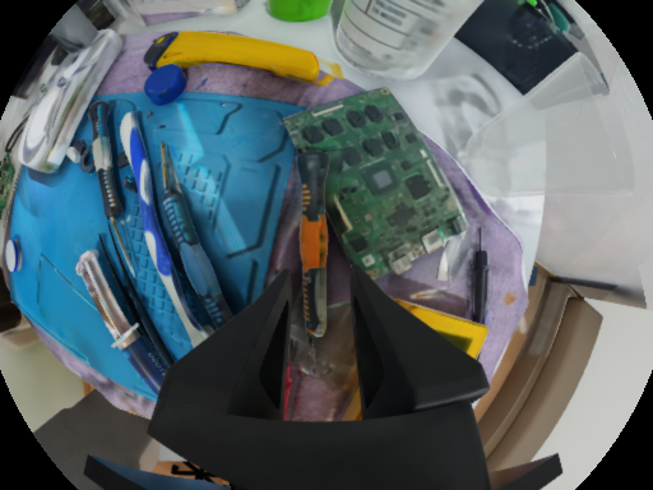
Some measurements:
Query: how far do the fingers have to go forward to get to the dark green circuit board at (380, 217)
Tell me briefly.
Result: About 37 mm, forward only.
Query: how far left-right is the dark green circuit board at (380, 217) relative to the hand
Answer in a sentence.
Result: I'd say 35 mm right.
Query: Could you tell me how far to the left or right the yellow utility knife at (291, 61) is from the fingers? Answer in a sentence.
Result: My estimate is 18 mm left.
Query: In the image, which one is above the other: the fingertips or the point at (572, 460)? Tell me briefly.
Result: The fingertips appear above the point at (572, 460) in the image.
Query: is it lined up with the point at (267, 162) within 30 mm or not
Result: no
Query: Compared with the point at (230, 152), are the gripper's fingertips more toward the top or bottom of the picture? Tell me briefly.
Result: The gripper's fingertips are closer to the bottom edge than the point at (230, 152).
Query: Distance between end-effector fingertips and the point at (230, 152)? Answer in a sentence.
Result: I'd put it at 92 mm.
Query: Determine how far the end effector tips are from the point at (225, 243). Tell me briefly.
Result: 61 mm away.
